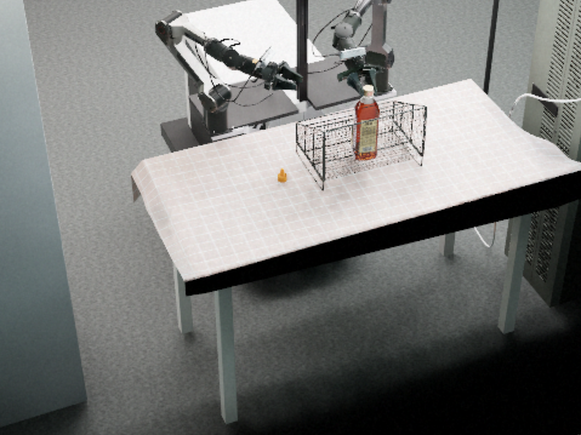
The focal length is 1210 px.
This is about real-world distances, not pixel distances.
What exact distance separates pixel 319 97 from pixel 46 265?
1.123 metres

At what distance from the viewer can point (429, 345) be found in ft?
14.281

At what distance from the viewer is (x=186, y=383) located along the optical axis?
4.221 m

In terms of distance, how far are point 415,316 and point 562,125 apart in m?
0.902

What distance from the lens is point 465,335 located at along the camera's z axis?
14.415 feet

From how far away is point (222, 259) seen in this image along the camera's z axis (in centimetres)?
359.2

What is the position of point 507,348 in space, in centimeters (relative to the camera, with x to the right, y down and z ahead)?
(77.9, 47.0, 434.2)

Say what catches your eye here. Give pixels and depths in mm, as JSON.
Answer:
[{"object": "black wire rack", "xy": [419, 150], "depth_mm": 3883}]

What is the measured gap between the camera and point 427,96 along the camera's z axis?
4243mm

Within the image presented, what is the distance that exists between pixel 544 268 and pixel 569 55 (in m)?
0.901

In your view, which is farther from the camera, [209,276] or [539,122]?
[539,122]

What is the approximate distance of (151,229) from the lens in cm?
484.7

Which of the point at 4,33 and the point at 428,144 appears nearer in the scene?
the point at 4,33

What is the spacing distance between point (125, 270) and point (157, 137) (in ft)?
2.840

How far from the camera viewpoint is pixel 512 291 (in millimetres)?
4260

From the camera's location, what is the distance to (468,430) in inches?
159.66

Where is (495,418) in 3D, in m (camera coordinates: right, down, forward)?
(0.693, 0.680, 4.095)
